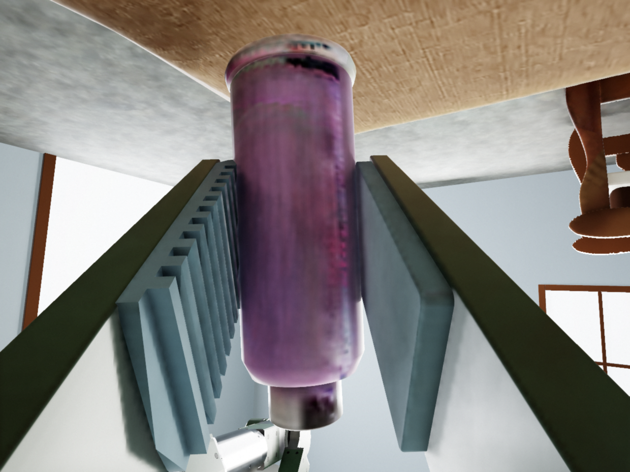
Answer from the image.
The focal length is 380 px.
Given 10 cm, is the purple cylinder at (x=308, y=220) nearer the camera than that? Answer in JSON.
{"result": true}

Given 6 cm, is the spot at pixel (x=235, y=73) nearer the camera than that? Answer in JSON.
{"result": false}

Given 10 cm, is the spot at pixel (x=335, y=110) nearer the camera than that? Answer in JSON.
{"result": true}

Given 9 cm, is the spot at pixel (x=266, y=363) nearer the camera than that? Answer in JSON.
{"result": true}

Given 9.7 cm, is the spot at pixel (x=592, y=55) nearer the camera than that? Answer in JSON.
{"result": false}

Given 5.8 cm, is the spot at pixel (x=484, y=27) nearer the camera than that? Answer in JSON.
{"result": false}

